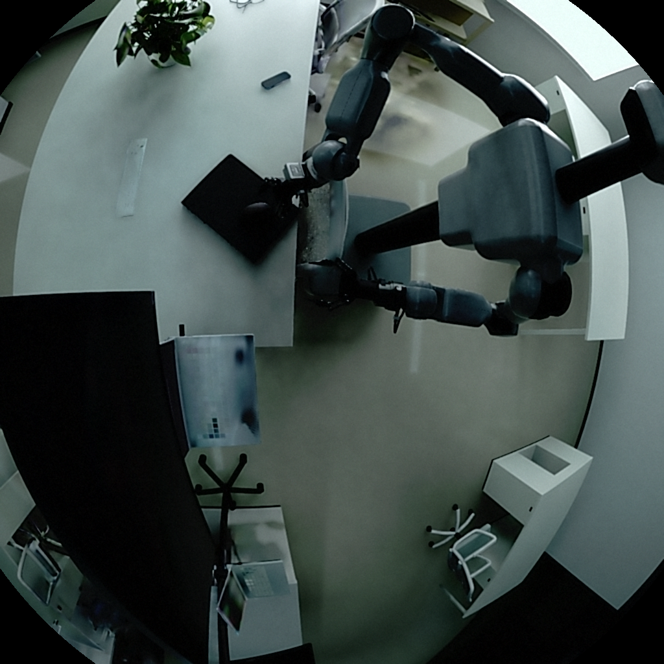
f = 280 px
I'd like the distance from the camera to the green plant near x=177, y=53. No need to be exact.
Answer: 54 centimeters
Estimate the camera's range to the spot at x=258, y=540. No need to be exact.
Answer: 144 centimeters
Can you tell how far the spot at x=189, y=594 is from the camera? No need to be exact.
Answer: 29 centimeters
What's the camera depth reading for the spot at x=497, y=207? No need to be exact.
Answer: 47 centimeters
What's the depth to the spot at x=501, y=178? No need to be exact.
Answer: 44 centimeters
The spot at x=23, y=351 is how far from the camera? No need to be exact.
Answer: 12 centimeters
